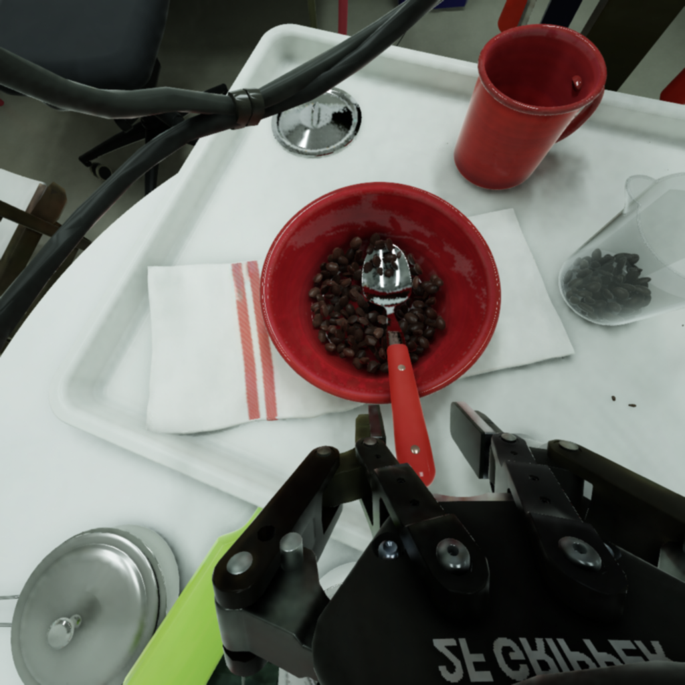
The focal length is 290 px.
From the lens, the red handled spoon seen at (405, 405) is about 15.8 centimetres away.
From the camera's viewpoint, the farther of the dark beans seen at (419, 330) and pixel (386, 629) is the dark beans seen at (419, 330).
In this image, the depth of pixel (92, 607) is roughly 18.2 centimetres.
